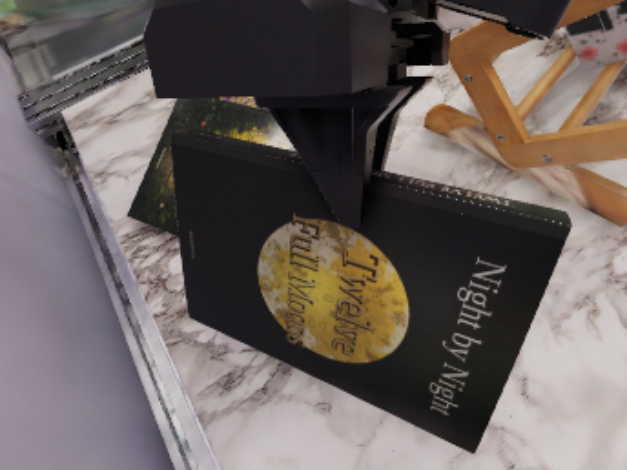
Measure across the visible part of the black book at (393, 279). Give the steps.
Actual size: about 21.3 cm
Opposite edges: (175, 189), (526, 335)
Size in the image = sqrt((526 - 175)^2 + (335 - 189)^2) = 380 px
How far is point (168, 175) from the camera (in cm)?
37.6
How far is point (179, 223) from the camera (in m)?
0.243
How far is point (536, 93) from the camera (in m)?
0.369
